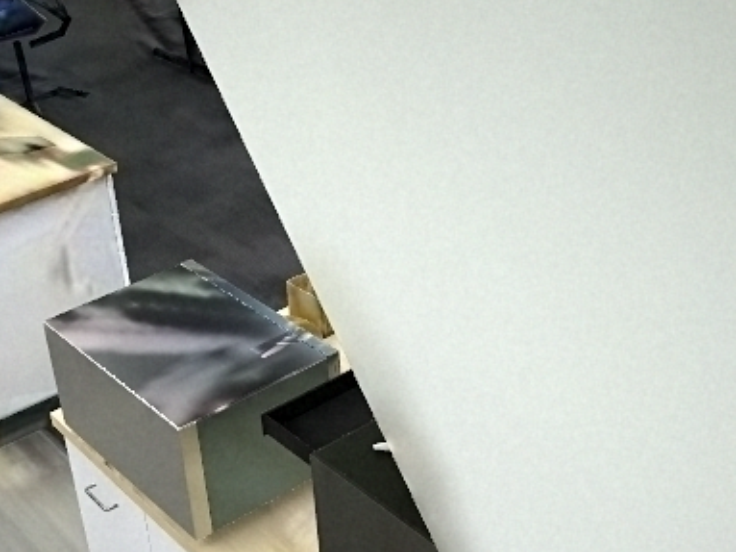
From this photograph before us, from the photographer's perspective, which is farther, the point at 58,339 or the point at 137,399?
the point at 58,339

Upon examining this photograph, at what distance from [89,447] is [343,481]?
3.231 ft

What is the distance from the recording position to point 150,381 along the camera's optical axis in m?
2.51

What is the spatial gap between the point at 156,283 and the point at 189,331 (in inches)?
9.13

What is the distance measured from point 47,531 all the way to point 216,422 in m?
1.75

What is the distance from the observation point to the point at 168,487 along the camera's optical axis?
98.95 inches

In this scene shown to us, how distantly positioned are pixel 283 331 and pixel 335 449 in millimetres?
585

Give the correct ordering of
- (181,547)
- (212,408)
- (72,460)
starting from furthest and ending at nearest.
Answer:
(72,460)
(181,547)
(212,408)

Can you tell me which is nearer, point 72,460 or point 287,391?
point 287,391

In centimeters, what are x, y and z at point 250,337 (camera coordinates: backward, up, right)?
(-263.5, -12.7, -24.1)

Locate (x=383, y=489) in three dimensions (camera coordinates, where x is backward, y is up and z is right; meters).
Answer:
(-2.004, -0.335, 0.024)

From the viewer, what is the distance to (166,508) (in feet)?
8.41

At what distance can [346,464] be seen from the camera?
81.25 inches

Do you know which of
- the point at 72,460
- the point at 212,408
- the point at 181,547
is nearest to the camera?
the point at 212,408

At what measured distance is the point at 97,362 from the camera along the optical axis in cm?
258.2

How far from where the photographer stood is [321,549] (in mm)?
2184

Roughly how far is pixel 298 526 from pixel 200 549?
201 mm

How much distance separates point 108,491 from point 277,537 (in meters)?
0.54

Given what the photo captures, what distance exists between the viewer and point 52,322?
2.73m

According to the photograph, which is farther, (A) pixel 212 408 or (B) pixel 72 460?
(B) pixel 72 460

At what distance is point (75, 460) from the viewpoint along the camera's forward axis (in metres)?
2.99

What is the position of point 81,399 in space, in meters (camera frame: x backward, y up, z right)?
(-2.720, -0.263, -0.612)

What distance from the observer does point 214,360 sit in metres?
2.57
